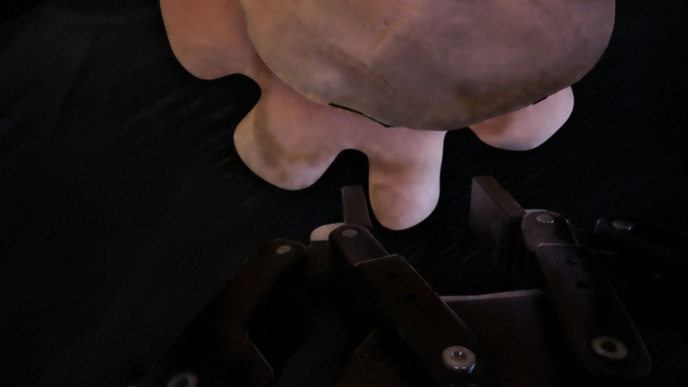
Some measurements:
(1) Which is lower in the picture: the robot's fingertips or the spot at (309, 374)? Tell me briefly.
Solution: In the picture, the spot at (309, 374) appears lower than the robot's fingertips.
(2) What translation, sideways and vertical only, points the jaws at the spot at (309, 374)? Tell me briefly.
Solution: Correction is 4.5 centimeters left and 10.0 centimeters down.
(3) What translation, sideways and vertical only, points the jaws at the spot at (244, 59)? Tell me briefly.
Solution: Correction is 6.3 centimeters left and 5.3 centimeters up.
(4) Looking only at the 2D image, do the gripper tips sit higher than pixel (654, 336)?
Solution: Yes.
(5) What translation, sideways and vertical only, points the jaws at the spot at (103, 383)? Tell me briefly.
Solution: Correction is 14.7 centimeters left and 10.2 centimeters down.
